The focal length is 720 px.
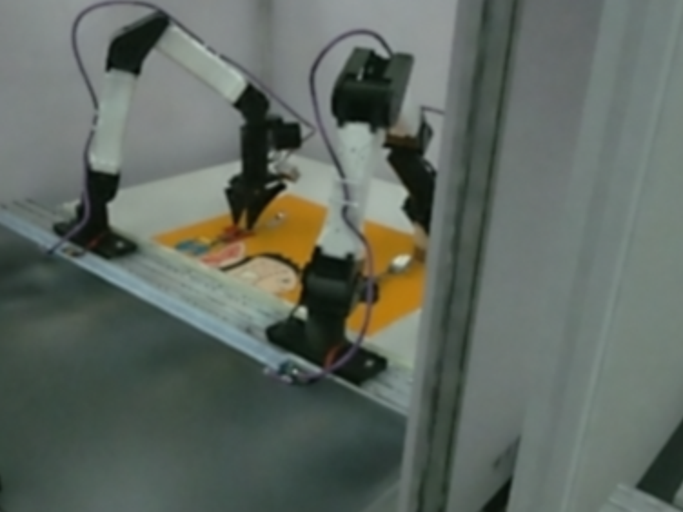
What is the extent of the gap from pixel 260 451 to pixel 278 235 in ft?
2.319

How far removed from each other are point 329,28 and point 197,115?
428 mm

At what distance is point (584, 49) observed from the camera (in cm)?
74.0

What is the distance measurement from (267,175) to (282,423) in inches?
26.65

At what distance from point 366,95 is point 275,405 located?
1.481 feet

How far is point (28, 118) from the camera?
1608 millimetres

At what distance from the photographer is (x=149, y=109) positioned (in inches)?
72.89

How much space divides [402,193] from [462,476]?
1098mm

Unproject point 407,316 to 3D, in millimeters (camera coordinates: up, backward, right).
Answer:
(-105, -1241, 114)

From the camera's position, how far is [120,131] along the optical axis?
1.369 meters

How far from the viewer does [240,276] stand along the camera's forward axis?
1.343 metres

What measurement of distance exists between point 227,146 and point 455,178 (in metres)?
1.602

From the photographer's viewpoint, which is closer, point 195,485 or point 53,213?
point 195,485

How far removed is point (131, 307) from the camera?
1211 mm

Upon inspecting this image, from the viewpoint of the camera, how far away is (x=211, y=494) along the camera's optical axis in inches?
32.19

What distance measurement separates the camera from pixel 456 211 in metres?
0.591

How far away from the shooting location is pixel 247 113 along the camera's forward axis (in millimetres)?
1407

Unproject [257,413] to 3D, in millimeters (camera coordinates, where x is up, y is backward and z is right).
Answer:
(-209, -963, -112)

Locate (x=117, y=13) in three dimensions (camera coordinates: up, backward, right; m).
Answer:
(0.566, -1.699, -0.524)
